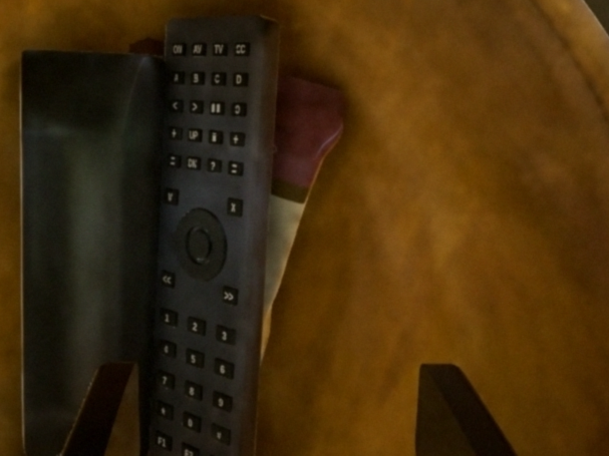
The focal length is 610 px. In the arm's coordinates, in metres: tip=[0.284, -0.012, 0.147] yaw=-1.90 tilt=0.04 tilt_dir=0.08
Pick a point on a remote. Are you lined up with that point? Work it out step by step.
Remote: pixel (198, 318)
Where the gripper would land: (268, 246)
Gap right in the image: about -0.025 m
Gap up in the image: about -0.025 m
Image right, in the arm's axes = (cos(yaw), sin(yaw)) = (cos(-1.90), sin(-1.90)) = (-0.323, -0.946)
Image up, in the arm's axes = (-sin(yaw), cos(yaw)) = (0.946, -0.323)
Move = gap right * image right + gap up * image up = -0.025 * (-0.323, -0.946) + (-0.025) * (0.946, -0.323) = (-0.016, 0.032) m
New position = tip + move = (0.284, -0.012) + (-0.016, 0.032) = (0.268, 0.020) m
Length of the move = sqrt((-0.016)^2 + 0.032^2) = 0.036 m
Lined up (within 0.02 m)? 0.036 >= 0.02, so no
